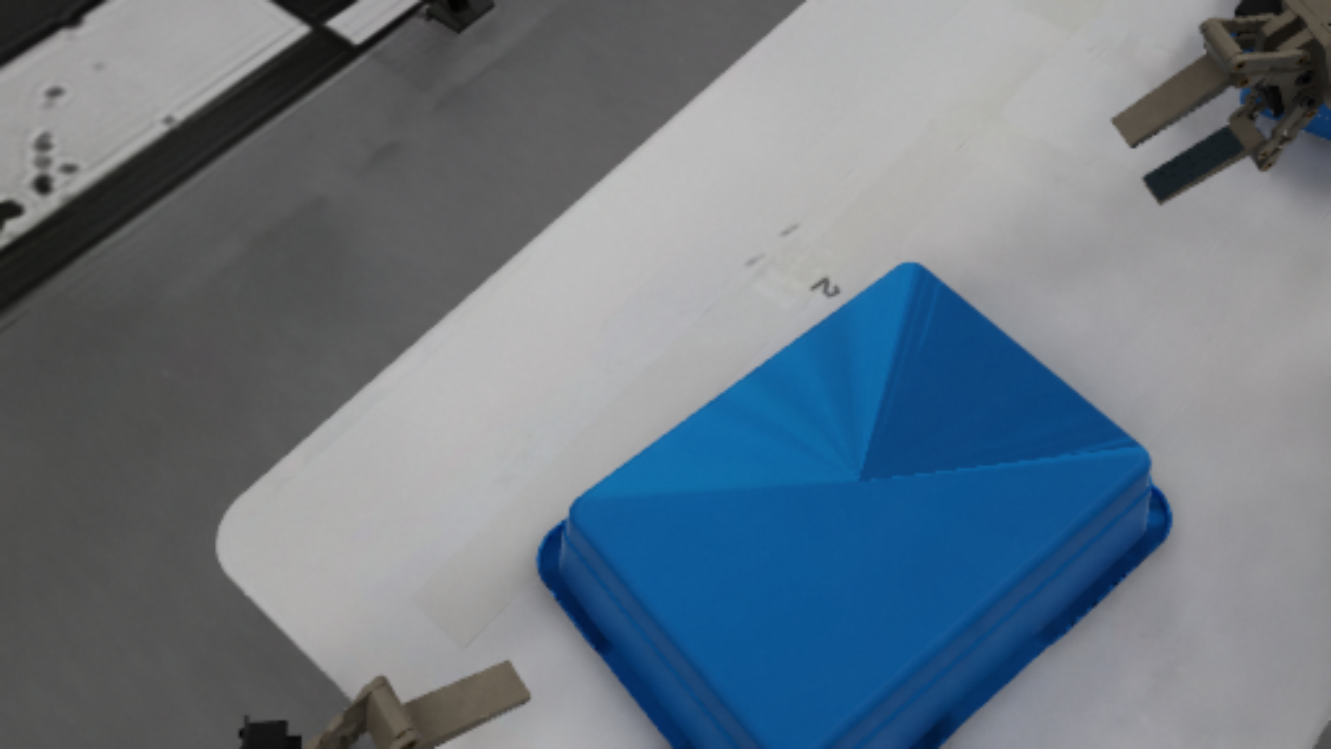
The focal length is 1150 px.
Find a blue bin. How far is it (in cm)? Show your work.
Position in the image: (874, 433)
Endpoints: (644, 714), (1060, 379)
Size in pixels = √((1060 - 644)² + (714 - 379)²) = 534 px
Real size ≈ 30.1 cm
Distance = focal length × real size / size in pixels = 1150 × 30.1 / 534 = 64.8 cm
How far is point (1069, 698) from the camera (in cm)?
63.9
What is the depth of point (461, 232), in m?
1.84
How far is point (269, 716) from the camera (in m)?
1.43
